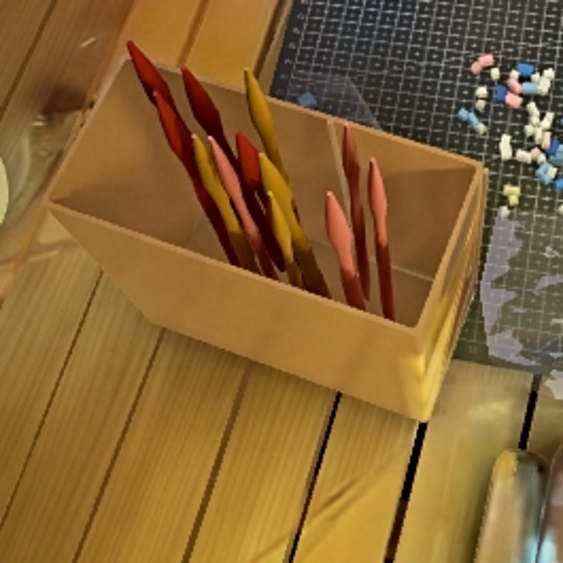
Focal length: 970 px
A string stretched from the pink modelling tools @ (355, 296) to point (9, 117) would measure 10.5 inches.
The camera sees the pink modelling tools @ (355, 296) at a depth of 14.8 inches.
The z-distance from the camera to point (555, 5) is 20.3 inches.
From the lens, point (268, 489) is about 18.0 inches away.
